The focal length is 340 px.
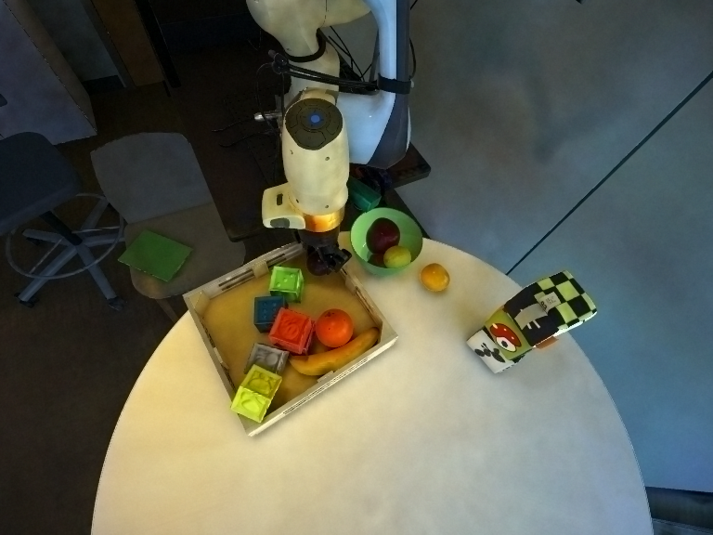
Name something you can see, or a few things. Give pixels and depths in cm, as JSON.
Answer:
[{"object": "red block", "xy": [295, 336], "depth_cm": 55.0}, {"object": "yellow green block", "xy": [249, 404], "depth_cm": 51.8}, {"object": "swivel chair", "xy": [47, 170], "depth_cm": 134.2}]

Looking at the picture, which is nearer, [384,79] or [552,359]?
[384,79]

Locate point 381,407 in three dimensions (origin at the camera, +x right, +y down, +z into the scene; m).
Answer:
(0.045, 0.254, 0.611)

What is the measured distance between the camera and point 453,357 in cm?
66.7

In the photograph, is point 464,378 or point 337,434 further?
point 464,378

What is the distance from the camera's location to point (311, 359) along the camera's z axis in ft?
1.97

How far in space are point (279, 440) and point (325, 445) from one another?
0.08 m

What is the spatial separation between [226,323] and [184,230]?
3.326 feet

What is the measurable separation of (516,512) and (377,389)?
293mm

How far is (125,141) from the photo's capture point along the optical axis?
123.8 cm

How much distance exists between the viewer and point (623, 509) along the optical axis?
0.56m

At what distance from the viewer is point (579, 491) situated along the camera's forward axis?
572 mm

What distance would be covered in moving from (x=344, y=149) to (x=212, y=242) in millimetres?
1219

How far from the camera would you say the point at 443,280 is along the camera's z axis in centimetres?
69.2

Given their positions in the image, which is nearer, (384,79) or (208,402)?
(384,79)

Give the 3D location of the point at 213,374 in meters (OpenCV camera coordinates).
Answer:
(-0.261, 0.196, 0.614)

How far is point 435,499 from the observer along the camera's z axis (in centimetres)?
55.0

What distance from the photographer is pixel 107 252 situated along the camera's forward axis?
160.1 cm
